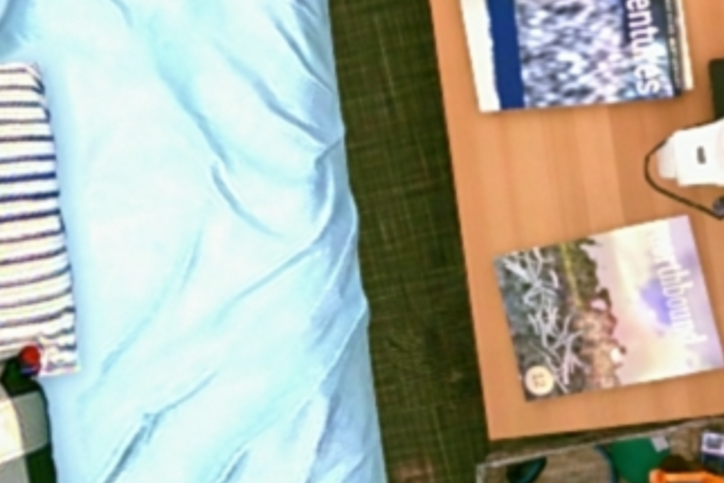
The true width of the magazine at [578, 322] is 0.26 m.
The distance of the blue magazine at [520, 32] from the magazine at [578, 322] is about 0.39 m.
